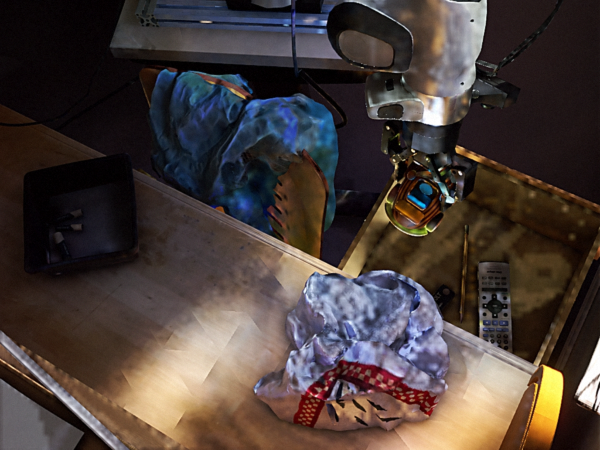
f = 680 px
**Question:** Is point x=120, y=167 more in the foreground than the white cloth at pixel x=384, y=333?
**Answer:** Nope.

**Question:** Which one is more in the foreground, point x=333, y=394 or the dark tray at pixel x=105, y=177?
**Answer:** Point x=333, y=394.

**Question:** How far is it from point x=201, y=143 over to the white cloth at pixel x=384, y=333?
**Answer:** Approx. 46.8 cm.

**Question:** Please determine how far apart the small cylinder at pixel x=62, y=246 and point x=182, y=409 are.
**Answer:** Approx. 32.0 cm.

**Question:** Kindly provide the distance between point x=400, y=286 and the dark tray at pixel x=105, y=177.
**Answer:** Approx. 50.5 cm.

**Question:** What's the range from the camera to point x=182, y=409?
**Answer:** Approx. 92.5 cm.

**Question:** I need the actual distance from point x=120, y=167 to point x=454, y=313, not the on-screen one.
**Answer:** Approx. 58.2 cm.

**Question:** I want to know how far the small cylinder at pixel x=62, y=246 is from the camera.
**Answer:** Approx. 104.3 cm.

